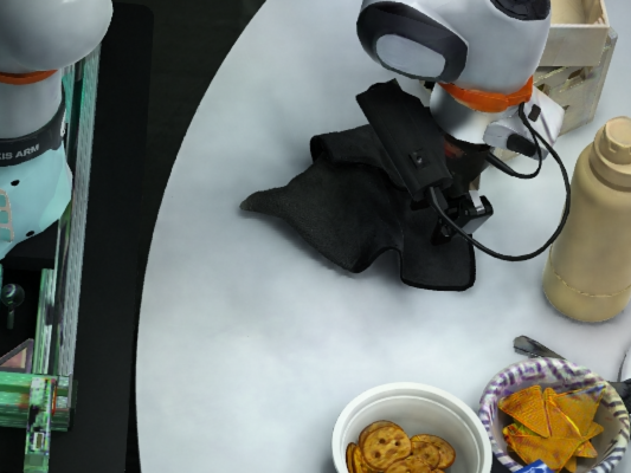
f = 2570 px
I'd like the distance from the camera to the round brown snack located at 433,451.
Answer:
2.49 meters
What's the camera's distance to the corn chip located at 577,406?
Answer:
2.55 meters
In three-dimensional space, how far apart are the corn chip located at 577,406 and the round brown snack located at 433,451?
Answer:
0.16 meters
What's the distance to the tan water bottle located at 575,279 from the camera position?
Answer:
2.59 meters
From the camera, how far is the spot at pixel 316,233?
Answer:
2.63 meters
